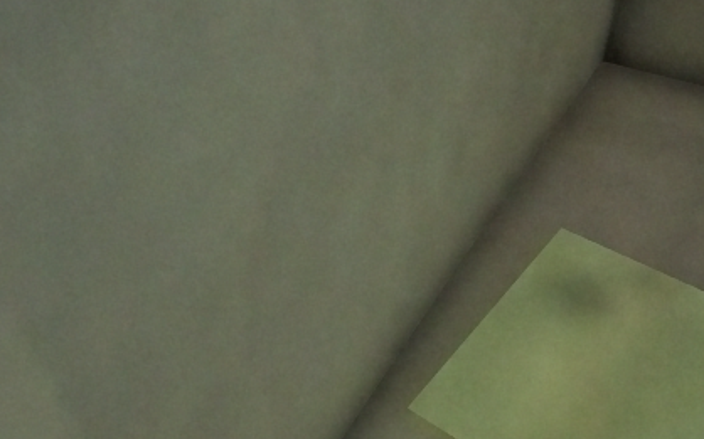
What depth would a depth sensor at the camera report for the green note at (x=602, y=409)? around 101 mm
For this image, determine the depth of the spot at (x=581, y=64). around 160 mm
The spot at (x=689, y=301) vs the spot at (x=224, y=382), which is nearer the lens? the spot at (x=224, y=382)
